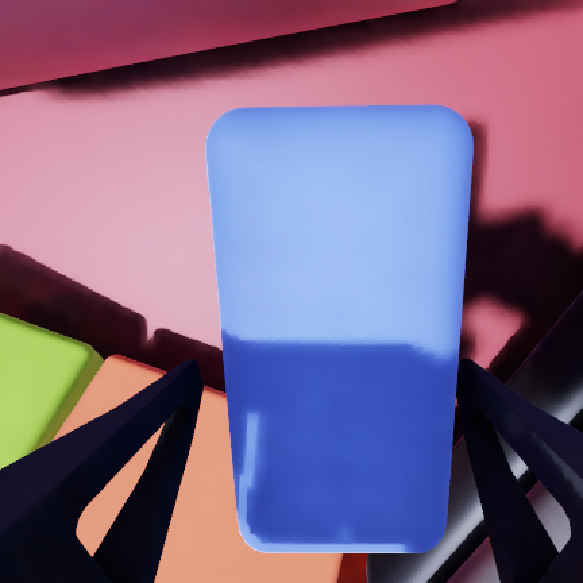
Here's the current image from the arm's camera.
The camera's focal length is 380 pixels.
**Question:** What depth would a depth sensor at the camera report for the blue block at (359, 477) in metres? Leave out the unit.
**Answer:** 0.120

**Question:** Planning a pinch grasp on the blue block at (359, 477): how wide is it in metres? Leave out the unit.
**Answer:** 0.071

**Question:** What is the real-world size of the blue block at (359, 477) at its longest in metres? Leave out the unit.
**Answer:** 0.139

